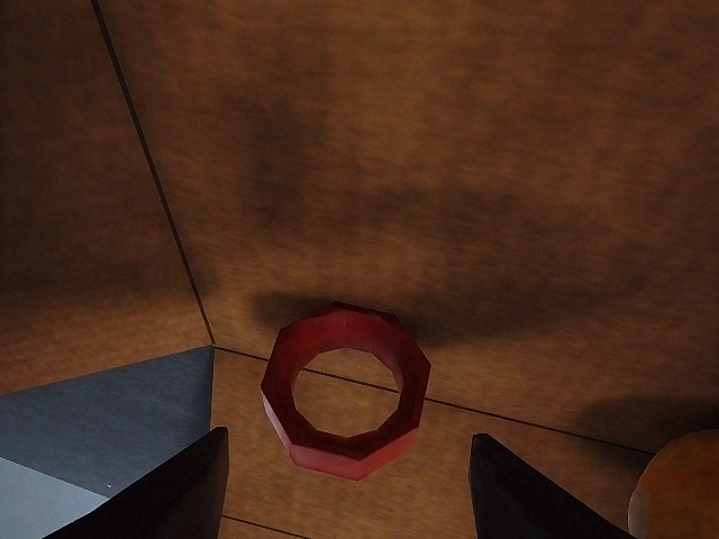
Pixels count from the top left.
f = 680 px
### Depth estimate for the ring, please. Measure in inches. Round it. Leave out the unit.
6

